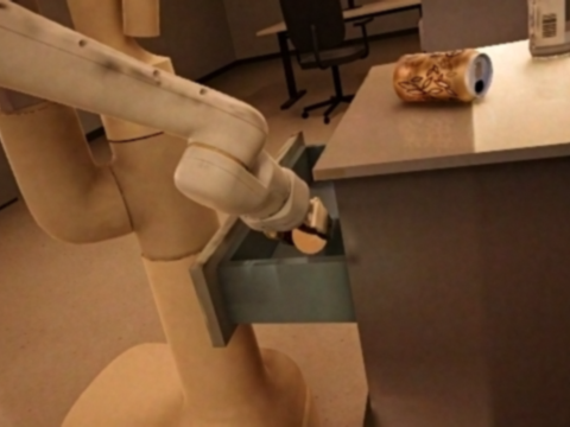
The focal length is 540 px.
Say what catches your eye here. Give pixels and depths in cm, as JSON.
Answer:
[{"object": "gold drink can", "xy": [418, 80], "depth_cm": 71.0}]

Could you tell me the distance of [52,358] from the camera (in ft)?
6.351

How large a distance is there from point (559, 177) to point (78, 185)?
64.5cm

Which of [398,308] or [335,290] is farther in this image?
[335,290]

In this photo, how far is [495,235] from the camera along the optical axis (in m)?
0.570

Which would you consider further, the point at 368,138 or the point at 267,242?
the point at 267,242

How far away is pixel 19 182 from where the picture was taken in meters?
0.796

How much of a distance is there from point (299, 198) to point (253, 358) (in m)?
0.477

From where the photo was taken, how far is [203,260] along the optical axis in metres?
0.693

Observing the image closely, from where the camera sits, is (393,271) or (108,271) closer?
(393,271)

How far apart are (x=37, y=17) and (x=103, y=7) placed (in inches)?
11.54

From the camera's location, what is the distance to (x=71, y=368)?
73.11 inches

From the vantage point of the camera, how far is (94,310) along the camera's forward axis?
2211 millimetres

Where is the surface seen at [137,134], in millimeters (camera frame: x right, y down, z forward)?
(-235, -125, 843)

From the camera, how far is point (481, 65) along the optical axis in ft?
2.226

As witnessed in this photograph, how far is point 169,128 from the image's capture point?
1.932 ft

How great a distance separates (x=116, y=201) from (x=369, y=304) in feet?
1.462

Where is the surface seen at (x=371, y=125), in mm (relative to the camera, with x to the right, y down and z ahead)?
(110, -113, 693)
